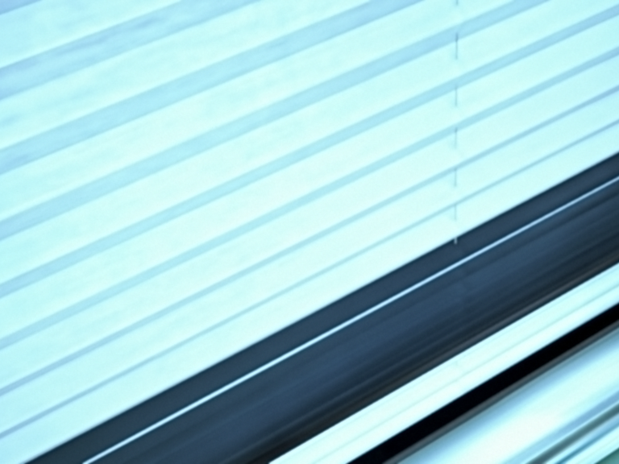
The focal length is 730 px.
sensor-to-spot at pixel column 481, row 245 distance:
22.2 inches
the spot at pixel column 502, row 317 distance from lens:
25.0 inches
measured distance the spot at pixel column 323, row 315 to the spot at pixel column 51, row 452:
8.1 inches
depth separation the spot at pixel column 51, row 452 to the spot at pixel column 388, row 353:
4.5 inches
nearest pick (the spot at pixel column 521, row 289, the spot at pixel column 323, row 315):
the spot at pixel column 323, row 315
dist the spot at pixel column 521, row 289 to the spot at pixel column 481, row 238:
3.6 inches
